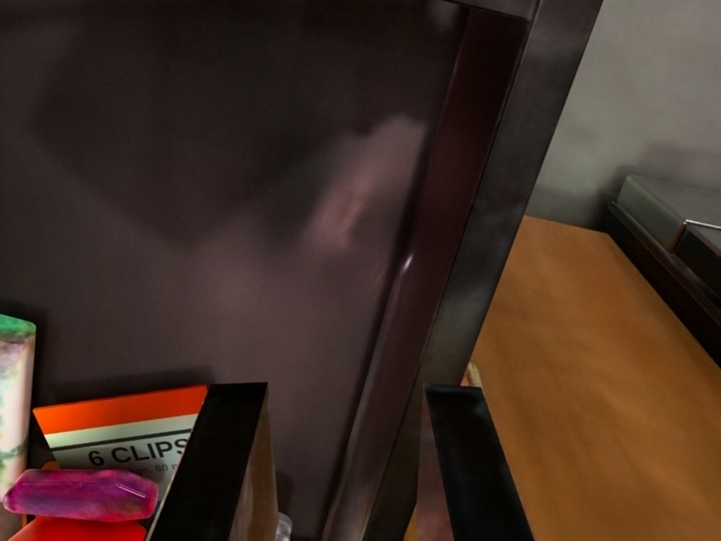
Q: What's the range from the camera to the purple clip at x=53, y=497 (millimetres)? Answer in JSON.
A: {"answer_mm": 247}
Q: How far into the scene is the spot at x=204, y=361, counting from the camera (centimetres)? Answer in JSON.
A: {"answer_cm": 26.1}
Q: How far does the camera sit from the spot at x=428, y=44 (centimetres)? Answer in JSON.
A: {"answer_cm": 20.3}
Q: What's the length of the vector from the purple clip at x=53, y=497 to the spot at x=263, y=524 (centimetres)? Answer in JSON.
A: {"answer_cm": 21.7}
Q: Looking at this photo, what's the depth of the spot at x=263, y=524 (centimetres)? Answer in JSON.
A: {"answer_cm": 7.0}
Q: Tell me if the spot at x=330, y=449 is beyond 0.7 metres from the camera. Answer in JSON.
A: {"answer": false}
